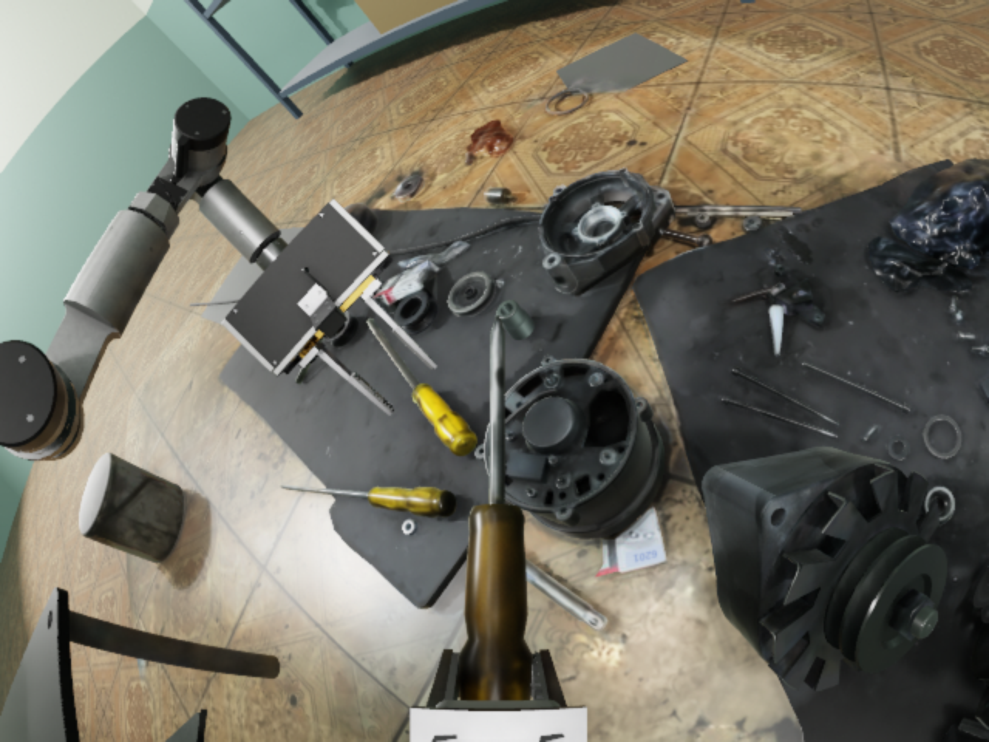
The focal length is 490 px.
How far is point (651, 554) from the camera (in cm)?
34.7
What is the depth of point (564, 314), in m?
0.511
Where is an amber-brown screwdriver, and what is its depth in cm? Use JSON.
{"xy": [495, 557], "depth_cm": 16.7}
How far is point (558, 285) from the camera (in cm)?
50.5
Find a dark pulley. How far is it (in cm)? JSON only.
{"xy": [867, 629], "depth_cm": 15.7}
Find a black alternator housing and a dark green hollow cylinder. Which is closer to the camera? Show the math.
Black alternator housing: pixel (577, 478), depth ≈ 32.2 cm
Dark green hollow cylinder: pixel (519, 322), depth ≈ 50.2 cm
Depths: 32.2 < 50.2
Answer: black alternator housing
